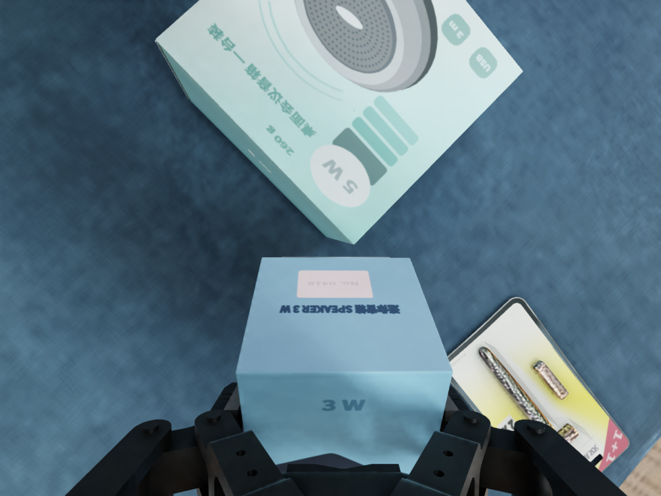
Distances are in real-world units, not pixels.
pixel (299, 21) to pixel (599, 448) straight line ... 45.2 cm.
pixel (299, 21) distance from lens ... 22.1 cm.
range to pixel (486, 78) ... 24.1 cm.
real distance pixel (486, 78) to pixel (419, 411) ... 21.2 cm.
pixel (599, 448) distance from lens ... 36.2 cm.
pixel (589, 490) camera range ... 9.2 cm.
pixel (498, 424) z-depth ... 34.7 cm.
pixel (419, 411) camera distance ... 12.8 cm.
